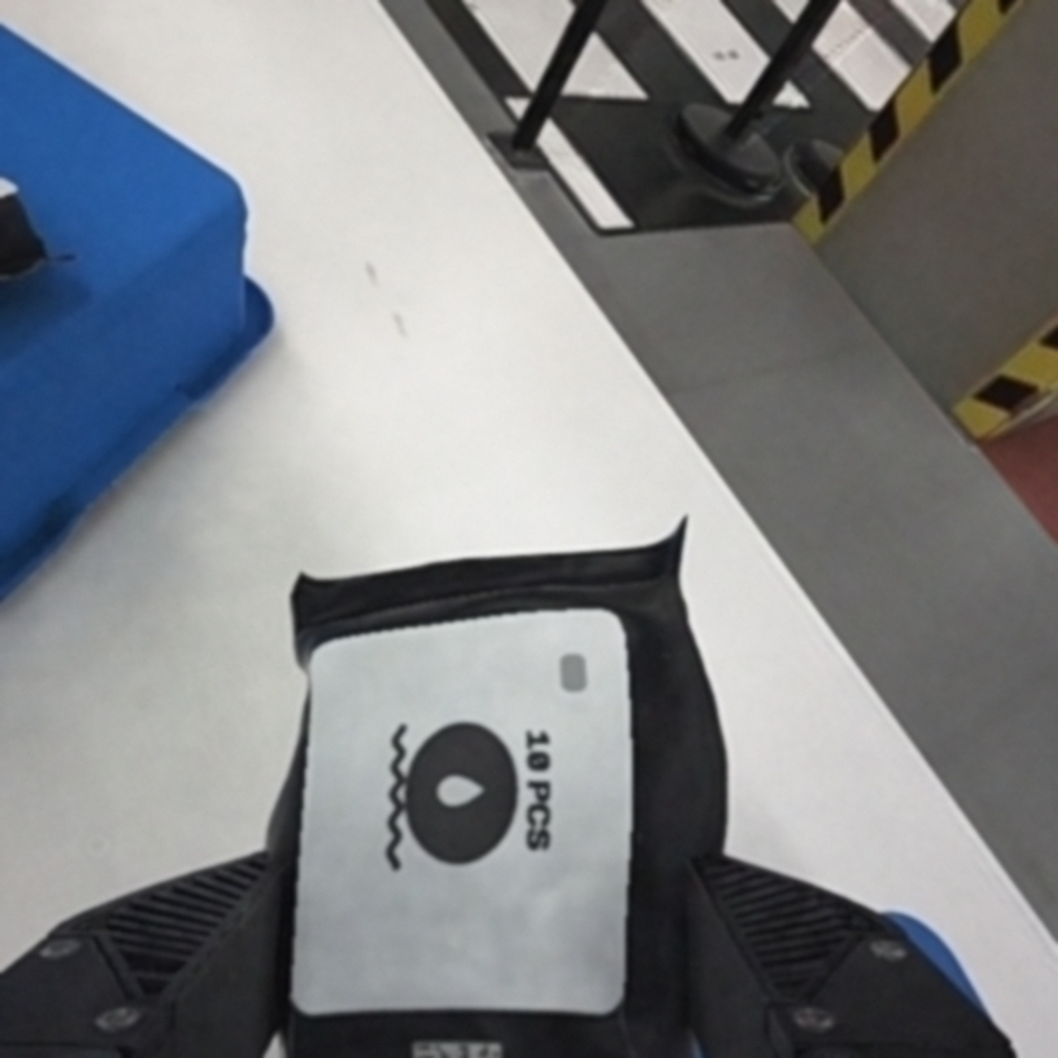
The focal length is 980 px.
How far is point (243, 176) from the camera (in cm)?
51.7
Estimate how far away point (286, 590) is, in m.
0.391
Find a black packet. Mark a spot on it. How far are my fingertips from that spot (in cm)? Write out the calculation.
Where the fingertips would meet: pixel (490, 901), depth ~ 18.1 cm
Black packet: pixel (471, 923), depth ~ 14.9 cm
Ahead = object depth - fingertip depth = 14.9 - 18.1 = -3.2 cm
Right of the fingertips ~ -0.2 cm
Down from the fingertips ~ -0.9 cm
Total distance = sqrt(ahead**2 + right**2 + down**2) = sqrt((-3.2)**2 + (-0.2)**2 + (-0.9)**2) = 3.3 cm
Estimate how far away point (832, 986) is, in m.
0.117
